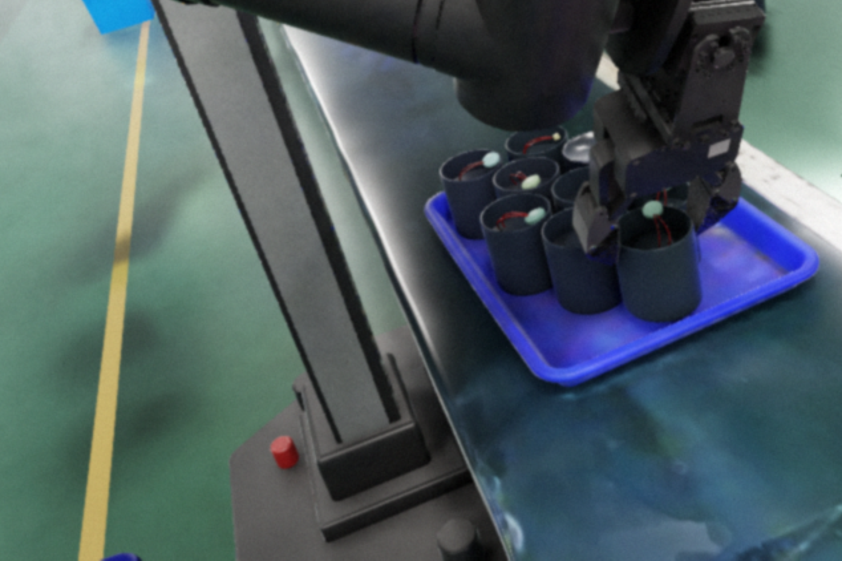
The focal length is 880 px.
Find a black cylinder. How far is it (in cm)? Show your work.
Location: (655, 297)
Edges: (649, 202), (665, 321)
Span in pixels = √((665 - 649)² + (321 - 202)²) = 120 px
Actual span ≈ 9.3 cm
Depth = focal length × actual span / span in pixels = 880 × 9.3 / 120 = 68.2 cm
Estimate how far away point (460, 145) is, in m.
1.073
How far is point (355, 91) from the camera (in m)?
1.320
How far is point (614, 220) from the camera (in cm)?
61.4
